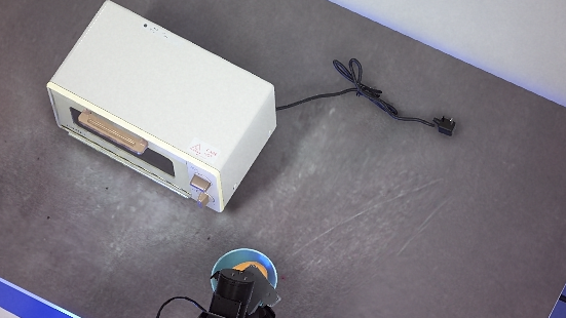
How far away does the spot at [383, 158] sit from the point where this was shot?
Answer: 13.5 ft.
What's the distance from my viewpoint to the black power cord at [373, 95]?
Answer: 13.6 ft.
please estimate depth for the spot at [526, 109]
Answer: 13.6 ft.
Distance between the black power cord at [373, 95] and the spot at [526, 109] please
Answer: 1.0 ft.
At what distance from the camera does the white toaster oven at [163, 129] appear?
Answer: 12.8 ft.
